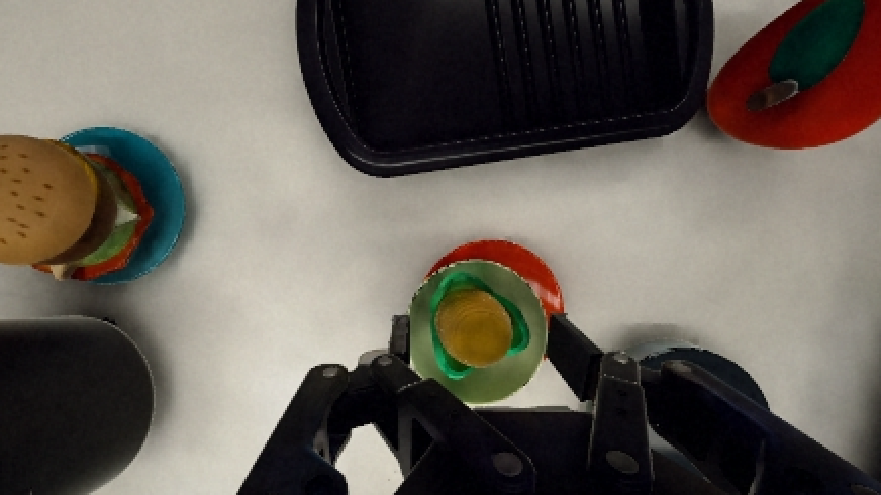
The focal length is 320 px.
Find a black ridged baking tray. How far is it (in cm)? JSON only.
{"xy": [613, 35], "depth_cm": 22.6}
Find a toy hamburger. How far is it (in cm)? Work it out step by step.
Location: (87, 215)
Endpoints: (23, 264), (56, 141)
Size in pixels = √((56 - 23)² + (264 - 141)²) = 127 px
Physical size ≈ 6.7 cm
Depth = focal length · physical size / size in pixels = 320 · 6.7 / 127 = 16.9 cm
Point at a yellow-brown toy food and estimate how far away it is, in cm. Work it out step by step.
Location: (471, 340)
Endpoints: (450, 273), (491, 363)
Size in pixels = √((491 - 450)² + (363 - 273)²) = 99 px
Physical size ≈ 4.6 cm
Depth = focal length · physical size / size in pixels = 320 · 4.6 / 99 = 14.9 cm
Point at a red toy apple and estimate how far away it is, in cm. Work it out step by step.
Location: (795, 81)
Endpoints: (780, 14), (862, 130)
Size in pixels = √((862 - 780)² + (130 - 14)²) = 142 px
Physical size ≈ 7.7 cm
Depth = focal length · physical size / size in pixels = 320 · 7.7 / 142 = 17.4 cm
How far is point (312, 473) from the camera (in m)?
0.072
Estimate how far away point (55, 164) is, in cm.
15.9
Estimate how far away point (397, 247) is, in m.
0.225
